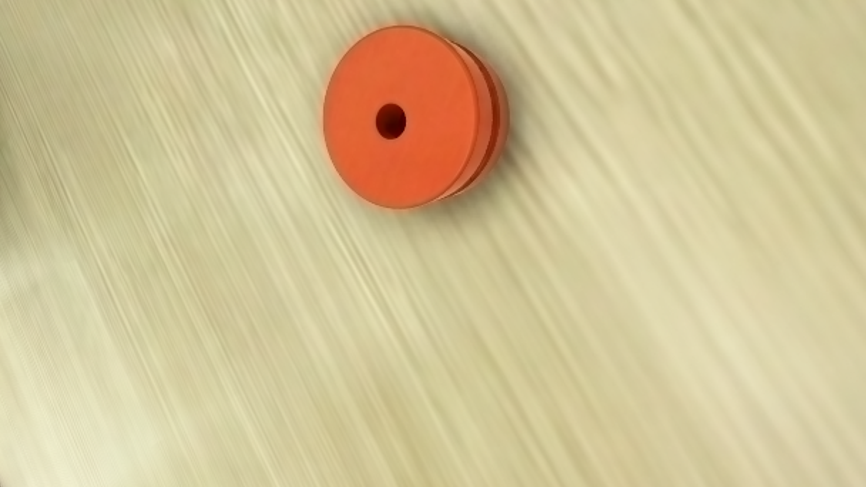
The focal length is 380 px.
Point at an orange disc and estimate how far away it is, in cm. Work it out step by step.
Location: (412, 79)
Edge pixels: (408, 25), (408, 208)
Size in the image = 208 - 25 = 183 px
Physical size ~ 3.5 cm
Depth = focal length * physical size / size in the image = 380 * 3.5 / 183 = 7.3 cm
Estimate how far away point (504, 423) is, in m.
0.099
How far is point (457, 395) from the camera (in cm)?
10.4
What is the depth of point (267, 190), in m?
0.127
